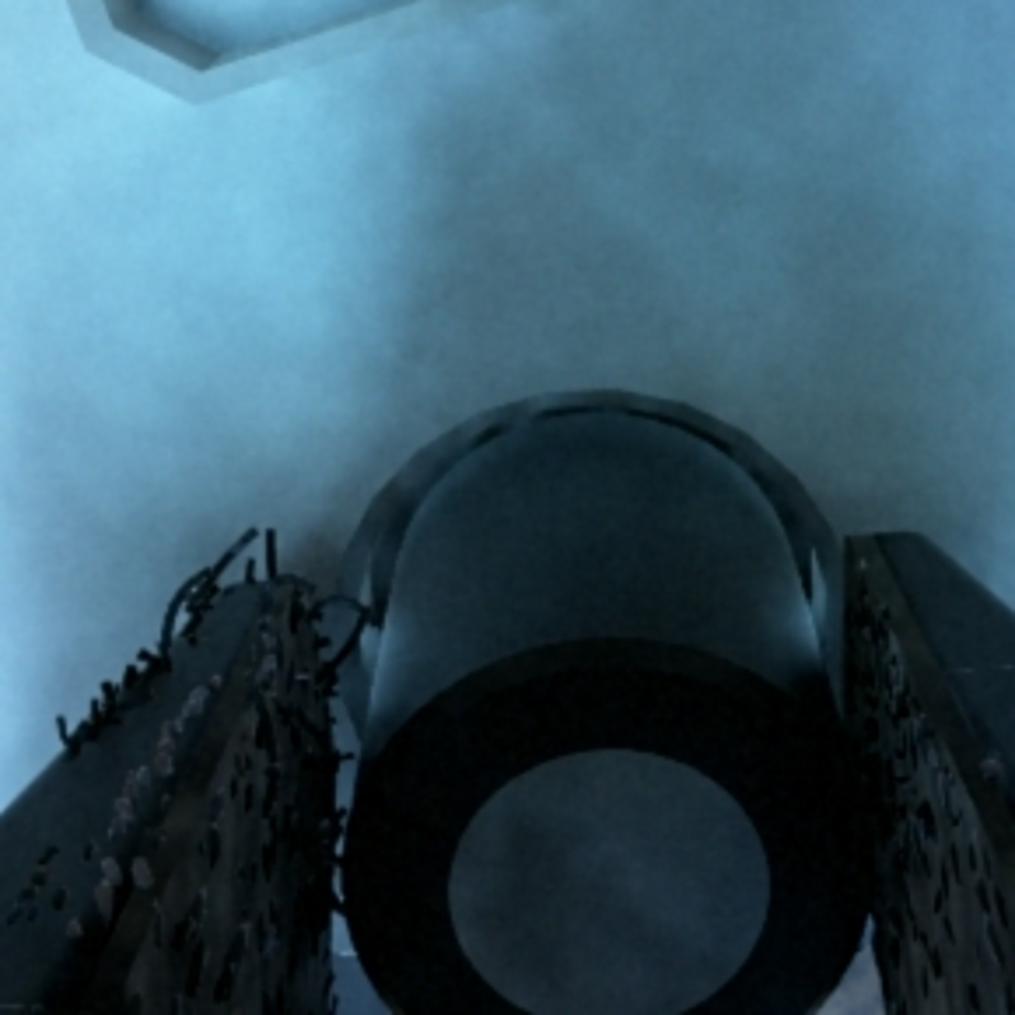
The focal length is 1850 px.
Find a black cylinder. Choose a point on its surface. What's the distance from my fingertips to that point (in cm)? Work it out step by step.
Where the fingertips would meet: at (594, 645), depth: about 10.2 cm
Black cylinder: at (617, 827), depth: about 8.8 cm
Forward = object depth - fingertip depth = 8.8 - 10.2 = -1.4 cm
Right of the fingertips: about 0.1 cm
Down from the fingertips: about 0.6 cm
Distance = sqrt(forward^2 + right^2 + down^2) = sqrt((-1.4)^2 + 0.1^2 + 0.6^2) = 1.5 cm
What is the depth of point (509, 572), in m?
0.095
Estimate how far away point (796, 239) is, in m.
0.106
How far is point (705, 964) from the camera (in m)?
0.090
